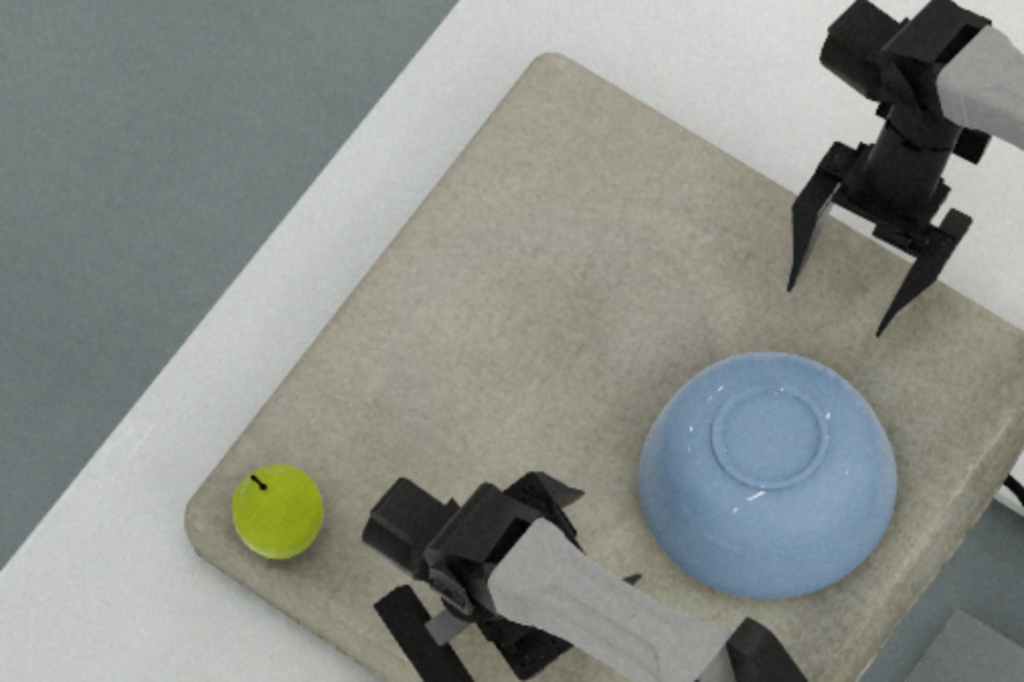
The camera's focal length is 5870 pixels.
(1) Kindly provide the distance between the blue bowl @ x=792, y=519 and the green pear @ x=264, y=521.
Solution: Approximately 40 cm.
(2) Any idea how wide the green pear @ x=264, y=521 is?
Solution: Approximately 7 cm.
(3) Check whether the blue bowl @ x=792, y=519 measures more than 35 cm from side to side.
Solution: No.
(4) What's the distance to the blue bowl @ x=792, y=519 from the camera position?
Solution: Approximately 445 cm.
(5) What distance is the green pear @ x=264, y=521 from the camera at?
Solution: Approximately 446 cm.
